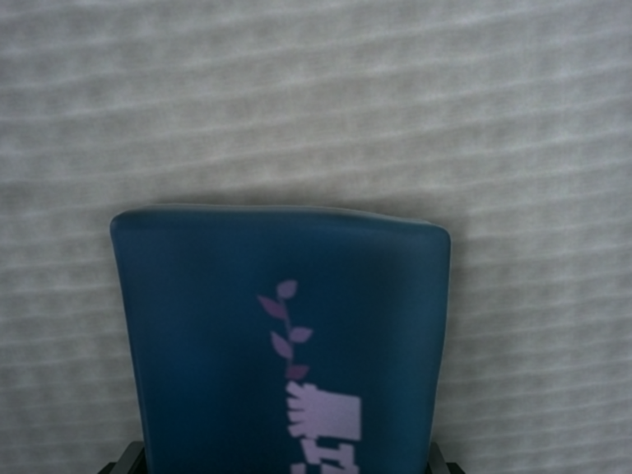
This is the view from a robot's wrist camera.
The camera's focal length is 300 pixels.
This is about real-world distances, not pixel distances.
spatial distance point x=341, y=304 to point x=328, y=373: 0.019 meters
camera depth of point x=306, y=417: 0.081 meters
range to point x=341, y=304: 0.073 meters
range to point x=145, y=355: 0.077 meters
distance from camera to point x=366, y=284: 0.072 meters
real distance point x=388, y=321 to point x=131, y=262: 0.063 meters
sensor-to-point x=328, y=373 distance: 0.077 meters
